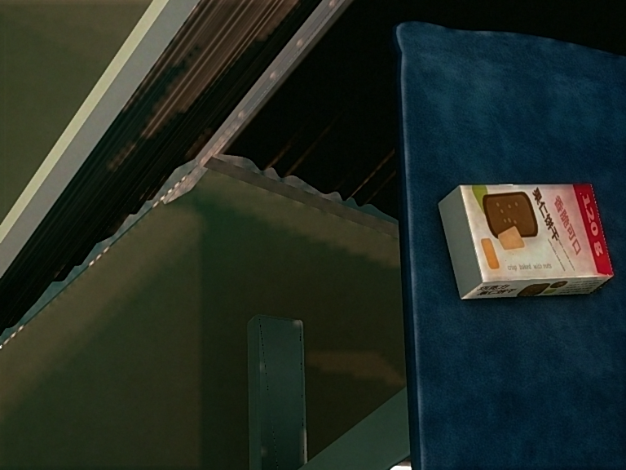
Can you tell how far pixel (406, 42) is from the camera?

2.13 metres.

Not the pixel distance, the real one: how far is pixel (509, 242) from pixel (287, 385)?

0.75 metres.

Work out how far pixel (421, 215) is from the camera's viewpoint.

2.05 metres.

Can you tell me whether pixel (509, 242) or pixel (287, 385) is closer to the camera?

Pixel (509, 242).

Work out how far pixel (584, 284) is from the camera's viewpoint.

2.06 metres.

